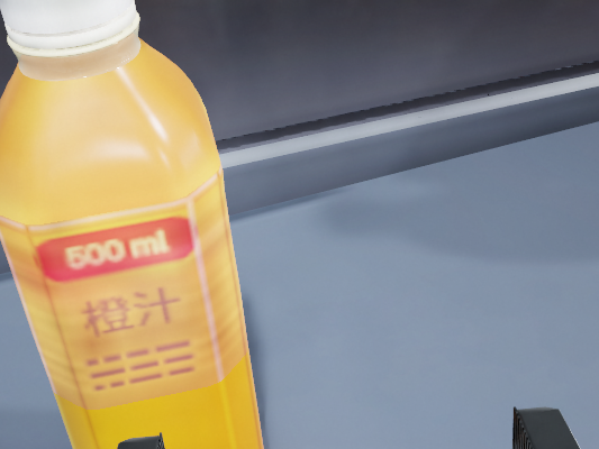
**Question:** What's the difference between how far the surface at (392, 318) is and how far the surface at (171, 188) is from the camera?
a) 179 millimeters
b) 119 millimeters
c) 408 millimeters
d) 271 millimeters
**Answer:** a) 179 millimeters

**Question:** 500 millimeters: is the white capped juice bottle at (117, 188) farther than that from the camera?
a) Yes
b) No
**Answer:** b) No

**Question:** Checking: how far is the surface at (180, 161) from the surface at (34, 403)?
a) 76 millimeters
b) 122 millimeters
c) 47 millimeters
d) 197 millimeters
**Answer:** d) 197 millimeters

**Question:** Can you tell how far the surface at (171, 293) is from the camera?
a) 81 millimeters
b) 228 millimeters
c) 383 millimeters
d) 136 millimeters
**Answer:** b) 228 millimeters

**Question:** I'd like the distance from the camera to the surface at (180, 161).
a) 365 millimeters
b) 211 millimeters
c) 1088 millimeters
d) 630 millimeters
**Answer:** b) 211 millimeters

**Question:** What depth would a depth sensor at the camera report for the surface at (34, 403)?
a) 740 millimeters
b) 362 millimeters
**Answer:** b) 362 millimeters

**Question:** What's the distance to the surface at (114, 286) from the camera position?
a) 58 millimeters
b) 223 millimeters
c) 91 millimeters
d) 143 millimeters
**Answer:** b) 223 millimeters

